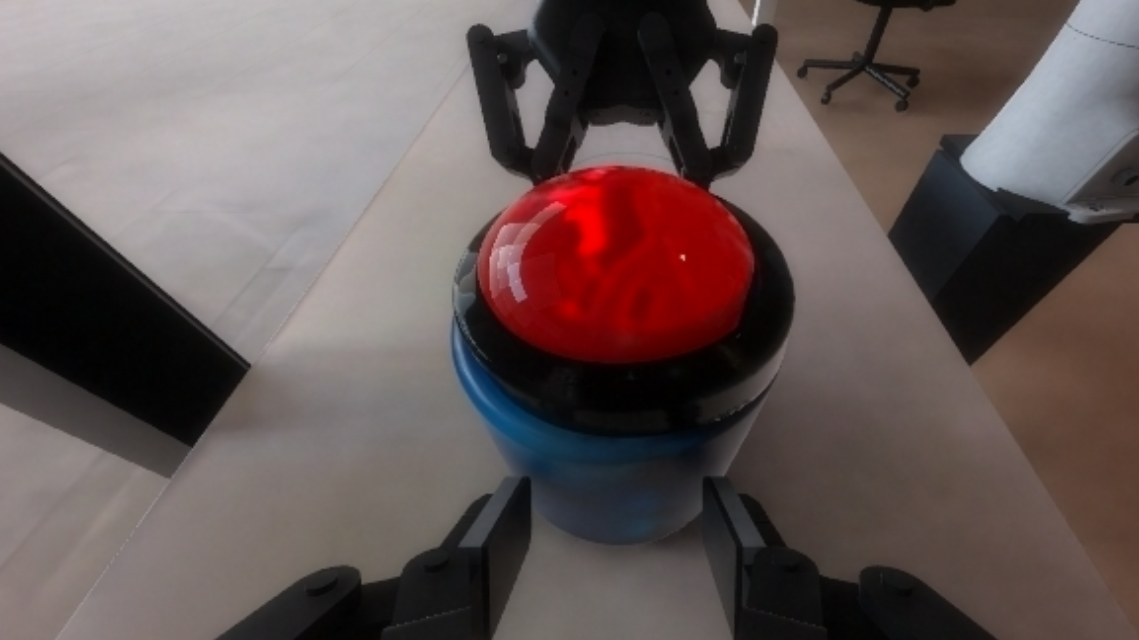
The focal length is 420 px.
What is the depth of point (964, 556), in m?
0.17
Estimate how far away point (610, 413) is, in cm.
9.7
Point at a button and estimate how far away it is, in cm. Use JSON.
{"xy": [638, 356], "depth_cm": 9.8}
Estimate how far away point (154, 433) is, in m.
0.20
